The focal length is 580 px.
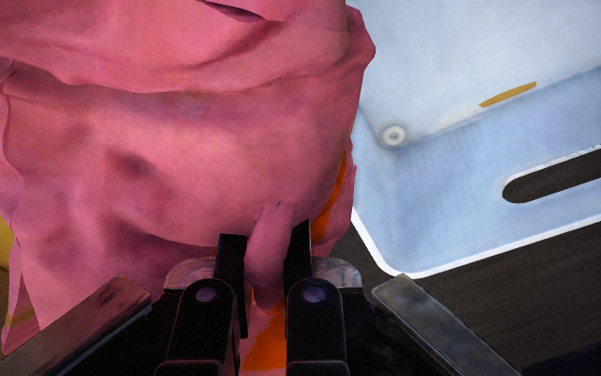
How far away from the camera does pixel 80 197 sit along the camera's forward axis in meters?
0.147

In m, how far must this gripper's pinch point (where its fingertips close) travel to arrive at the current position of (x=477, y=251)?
0.265

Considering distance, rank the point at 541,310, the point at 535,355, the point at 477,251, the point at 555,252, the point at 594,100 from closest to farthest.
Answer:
1. the point at 477,251
2. the point at 594,100
3. the point at 555,252
4. the point at 541,310
5. the point at 535,355

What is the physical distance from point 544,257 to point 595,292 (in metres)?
0.218

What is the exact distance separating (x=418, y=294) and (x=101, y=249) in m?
0.081

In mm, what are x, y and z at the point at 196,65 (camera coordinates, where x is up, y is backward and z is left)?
(25, -120, 21)

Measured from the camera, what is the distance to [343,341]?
0.390 ft

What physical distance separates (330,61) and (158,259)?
0.228 feet

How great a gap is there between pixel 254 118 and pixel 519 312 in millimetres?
1749

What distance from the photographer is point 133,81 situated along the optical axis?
4.78 inches

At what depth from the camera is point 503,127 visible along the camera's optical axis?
0.483m

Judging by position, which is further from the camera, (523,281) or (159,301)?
(523,281)

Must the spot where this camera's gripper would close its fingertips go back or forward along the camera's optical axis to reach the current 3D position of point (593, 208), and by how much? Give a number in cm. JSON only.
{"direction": "forward", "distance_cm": 20.8}

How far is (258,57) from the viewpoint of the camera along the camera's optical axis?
120 mm

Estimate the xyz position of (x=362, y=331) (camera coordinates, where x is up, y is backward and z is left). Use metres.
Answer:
(-0.031, -0.127, -0.013)

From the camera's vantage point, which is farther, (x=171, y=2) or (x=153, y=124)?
(x=153, y=124)

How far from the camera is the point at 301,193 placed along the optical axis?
142mm

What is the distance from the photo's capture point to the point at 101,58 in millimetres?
118

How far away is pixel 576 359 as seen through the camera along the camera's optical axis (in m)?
1.768

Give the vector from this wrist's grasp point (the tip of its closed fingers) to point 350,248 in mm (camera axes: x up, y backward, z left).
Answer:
(-157, -1419, -146)

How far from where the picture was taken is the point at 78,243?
154mm

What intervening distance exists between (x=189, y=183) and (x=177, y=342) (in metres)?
0.041

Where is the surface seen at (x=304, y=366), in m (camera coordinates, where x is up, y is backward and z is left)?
(-0.033, -0.108, -0.001)

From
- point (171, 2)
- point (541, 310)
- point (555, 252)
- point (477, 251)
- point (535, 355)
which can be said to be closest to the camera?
point (171, 2)

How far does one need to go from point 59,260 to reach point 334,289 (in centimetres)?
7.4

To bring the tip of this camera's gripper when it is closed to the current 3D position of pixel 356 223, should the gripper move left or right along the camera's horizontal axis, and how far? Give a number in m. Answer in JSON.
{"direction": "right", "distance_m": 0.046}
